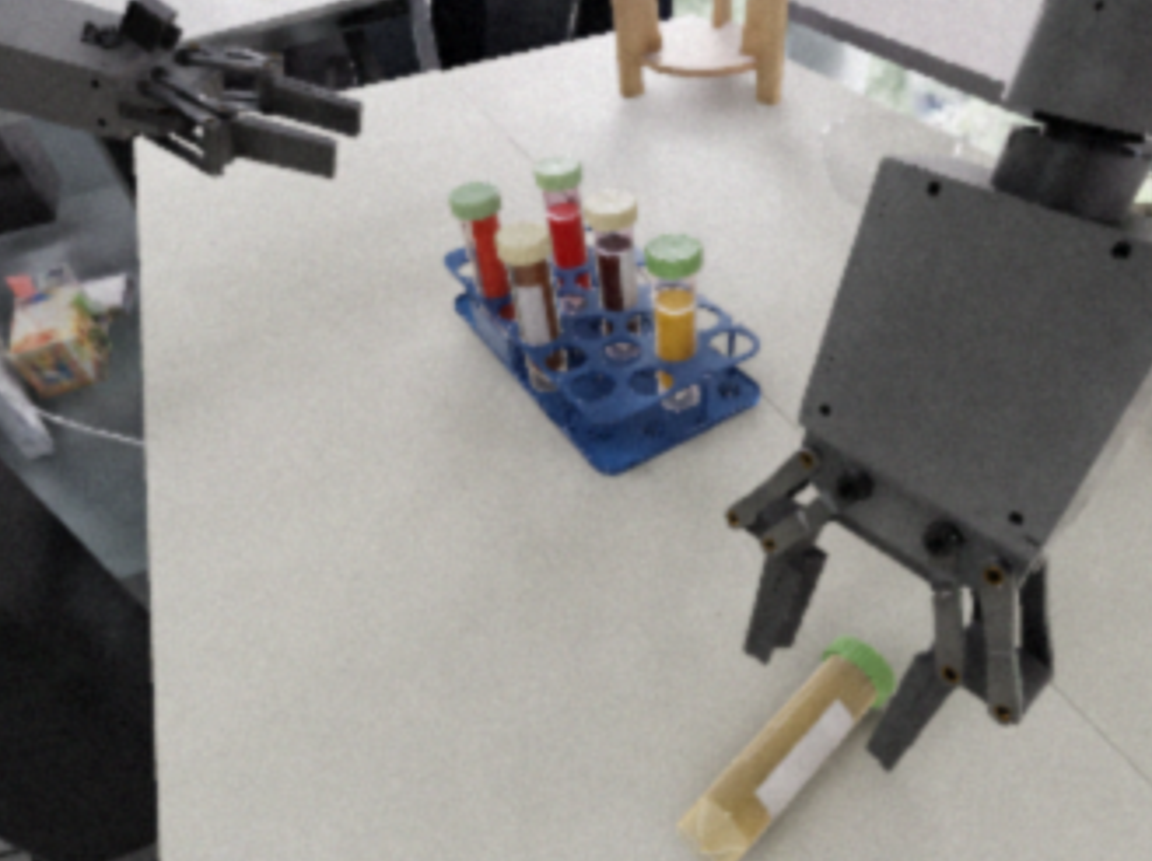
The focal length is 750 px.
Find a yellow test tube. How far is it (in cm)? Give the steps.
Position in the image: (761, 789)
Edges: (695, 856), (857, 667)
Size in the image = √((857 - 695)² + (856 - 667)²) = 249 px
True size ≈ 10.8 cm
Depth = focal length × true size / size in the image = 750 × 10.8 / 249 = 32.5 cm
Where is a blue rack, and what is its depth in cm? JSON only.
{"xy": [593, 390], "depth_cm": 53.2}
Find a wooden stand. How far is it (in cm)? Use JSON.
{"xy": [709, 40], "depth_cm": 91.6}
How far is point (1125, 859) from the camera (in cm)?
30.8
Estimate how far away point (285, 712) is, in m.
0.375
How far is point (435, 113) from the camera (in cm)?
92.6
